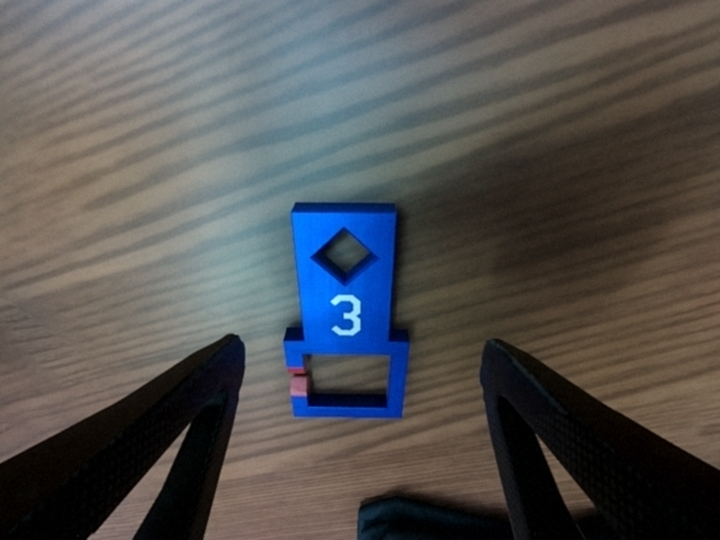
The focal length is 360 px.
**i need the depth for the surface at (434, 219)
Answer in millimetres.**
104 mm.

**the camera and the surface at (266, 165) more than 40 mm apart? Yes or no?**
Yes.

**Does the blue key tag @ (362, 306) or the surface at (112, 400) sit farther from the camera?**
The surface at (112, 400).

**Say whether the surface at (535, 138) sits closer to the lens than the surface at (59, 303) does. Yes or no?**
Yes.

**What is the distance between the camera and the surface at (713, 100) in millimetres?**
87 mm.

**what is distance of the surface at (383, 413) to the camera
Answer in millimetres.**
140 mm.

